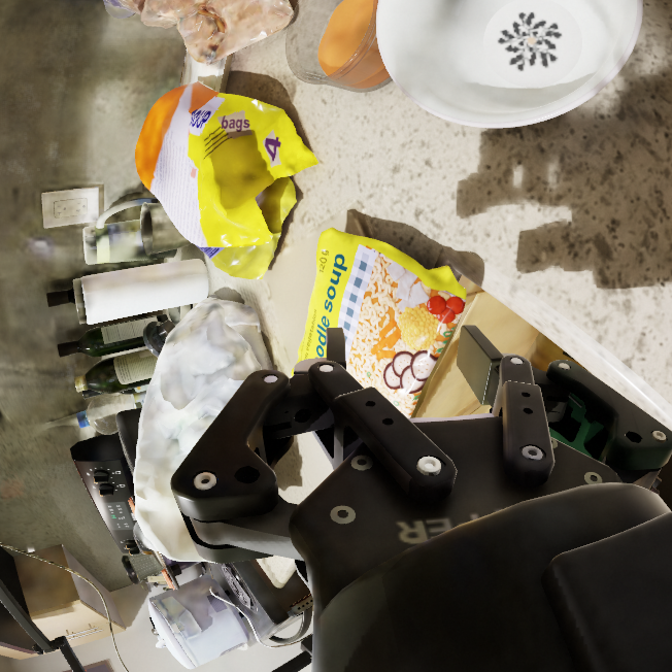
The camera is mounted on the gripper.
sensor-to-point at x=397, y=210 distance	26.2 centimetres
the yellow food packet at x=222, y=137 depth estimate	31.6 centimetres
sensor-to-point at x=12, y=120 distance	35.8 centimetres
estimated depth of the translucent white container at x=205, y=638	73.6 centimetres
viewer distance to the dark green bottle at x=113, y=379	69.4 centimetres
